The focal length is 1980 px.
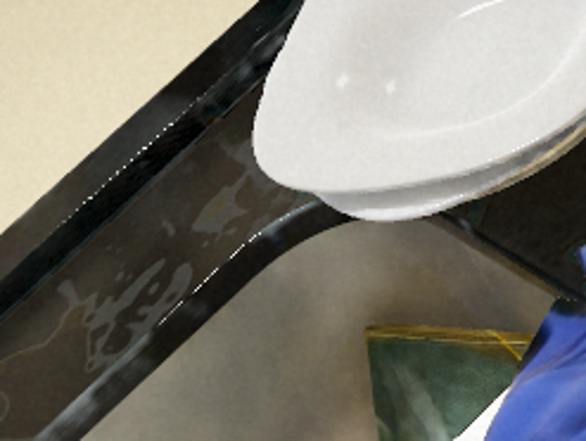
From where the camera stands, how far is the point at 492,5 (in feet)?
3.436

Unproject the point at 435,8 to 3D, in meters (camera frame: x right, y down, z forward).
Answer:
(0.076, -0.113, 1.062)

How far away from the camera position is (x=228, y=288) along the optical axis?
106.8cm

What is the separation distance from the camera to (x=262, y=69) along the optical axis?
116.5cm

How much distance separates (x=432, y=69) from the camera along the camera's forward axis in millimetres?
1037

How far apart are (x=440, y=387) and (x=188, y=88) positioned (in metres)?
0.237

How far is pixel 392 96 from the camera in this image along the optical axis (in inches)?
40.63

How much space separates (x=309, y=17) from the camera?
1077 millimetres

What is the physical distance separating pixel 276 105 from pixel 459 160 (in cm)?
14.4

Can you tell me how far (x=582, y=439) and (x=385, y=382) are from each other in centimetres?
63.7

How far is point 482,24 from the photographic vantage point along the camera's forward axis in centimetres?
104.1

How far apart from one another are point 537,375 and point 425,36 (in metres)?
0.566

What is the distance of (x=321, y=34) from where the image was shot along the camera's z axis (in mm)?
1063

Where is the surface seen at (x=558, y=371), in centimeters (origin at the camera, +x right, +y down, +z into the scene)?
(6.8, 3.8, 50.2)
